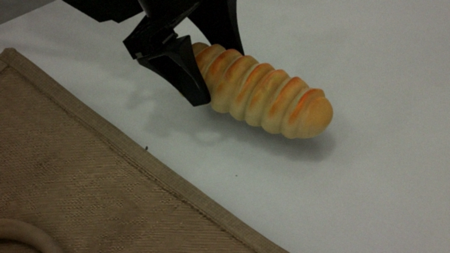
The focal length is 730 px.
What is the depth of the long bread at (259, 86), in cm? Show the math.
True span ~ 6.1 cm
Edge pixels: (245, 121), (269, 63)
Span in pixels = sqrt((269 - 245)**2 + (121 - 63)**2) = 63 px
Distance = focal length * true span / span in pixels = 730 * 6.1 / 63 = 70.7 cm
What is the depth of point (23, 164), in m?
0.591
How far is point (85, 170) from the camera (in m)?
0.587
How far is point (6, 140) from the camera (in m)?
0.608
